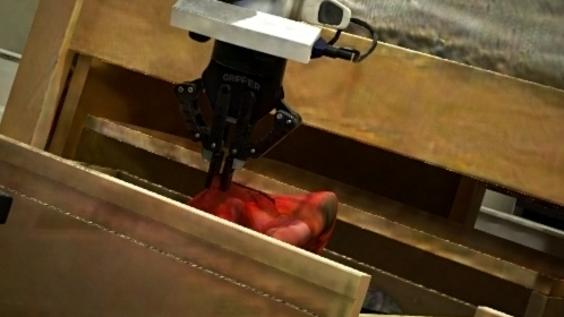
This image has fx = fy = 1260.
Could you tell me how far apart pixel (514, 53) and pixel (297, 236) really are?
(a) 124.6 cm
(b) 62.5 cm
(c) 31.4 cm
(d) 248.3 cm
c

ok so pixel (456, 296) and pixel (251, 54), which one is further away from the camera in this shot
(a) pixel (251, 54)
(b) pixel (456, 296)
b

Is the camera more than 280 cm away from pixel (297, 236)?
(a) Yes
(b) No
b

From this vantage point, how far off is pixel (102, 268)?
(a) 289.3 cm
(b) 109.5 cm
(c) 178.0 cm
b

In this picture, how far from the camera is pixel (514, 53)?
(a) 60.9 cm
(b) 127.2 cm
b

